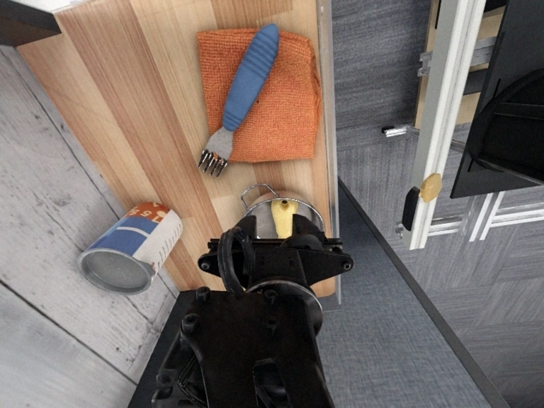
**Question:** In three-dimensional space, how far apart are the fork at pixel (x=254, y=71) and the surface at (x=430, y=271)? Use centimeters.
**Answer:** 146.6 cm

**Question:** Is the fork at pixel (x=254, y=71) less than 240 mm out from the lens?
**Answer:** yes

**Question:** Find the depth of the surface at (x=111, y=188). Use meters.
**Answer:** 0.229 m

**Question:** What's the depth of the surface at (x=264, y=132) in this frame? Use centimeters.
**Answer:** 19.1 cm

